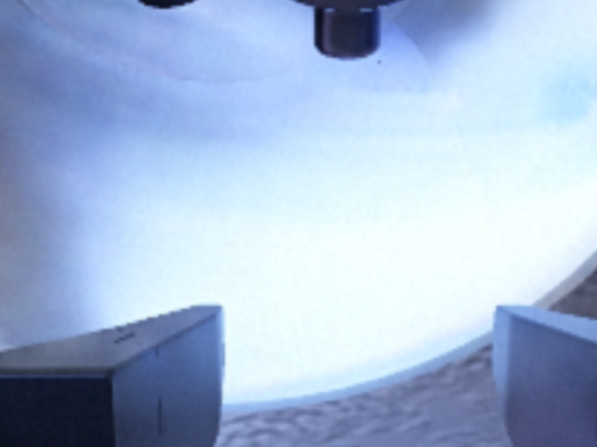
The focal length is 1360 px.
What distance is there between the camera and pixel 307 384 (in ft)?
0.823

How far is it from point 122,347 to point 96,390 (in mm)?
18

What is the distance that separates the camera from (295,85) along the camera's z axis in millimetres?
294

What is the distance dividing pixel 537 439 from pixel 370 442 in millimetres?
181

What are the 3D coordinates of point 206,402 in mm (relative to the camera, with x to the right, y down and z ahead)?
(-13, 25, 188)

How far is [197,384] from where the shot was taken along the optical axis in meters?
0.181

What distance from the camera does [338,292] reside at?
262 millimetres

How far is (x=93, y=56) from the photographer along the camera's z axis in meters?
0.289

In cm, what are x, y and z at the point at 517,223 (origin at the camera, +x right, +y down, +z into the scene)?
(4.0, 0.0, 24.5)

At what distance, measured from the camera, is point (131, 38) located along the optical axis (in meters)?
0.287

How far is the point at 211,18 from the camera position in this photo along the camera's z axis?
28.4 centimetres

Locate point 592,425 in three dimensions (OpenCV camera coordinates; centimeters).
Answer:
(3.5, 2.4, 16.2)

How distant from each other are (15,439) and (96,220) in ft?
0.451

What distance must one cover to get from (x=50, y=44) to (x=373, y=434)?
13.9 centimetres

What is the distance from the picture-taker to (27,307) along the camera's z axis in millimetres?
256

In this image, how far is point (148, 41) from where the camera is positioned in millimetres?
287
